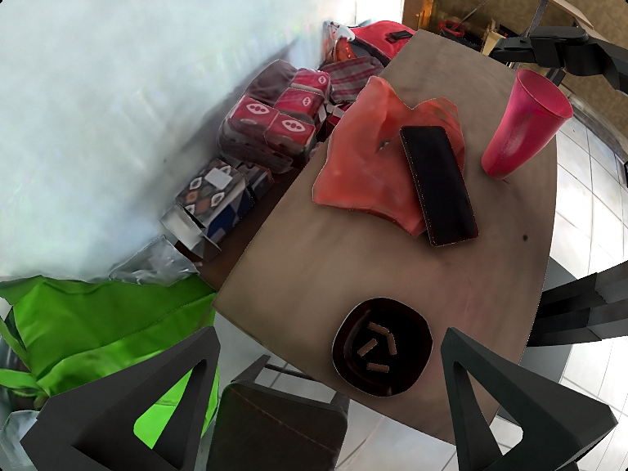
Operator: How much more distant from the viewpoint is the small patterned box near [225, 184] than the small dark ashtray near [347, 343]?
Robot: Approximately 339mm.
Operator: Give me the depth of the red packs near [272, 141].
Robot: Approximately 586mm.
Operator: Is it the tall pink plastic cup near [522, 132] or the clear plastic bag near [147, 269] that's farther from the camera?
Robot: The clear plastic bag.
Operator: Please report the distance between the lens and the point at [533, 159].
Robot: Approximately 358mm.
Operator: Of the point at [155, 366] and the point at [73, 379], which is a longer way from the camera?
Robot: The point at [73, 379].
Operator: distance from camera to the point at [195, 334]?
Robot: Approximately 94mm.
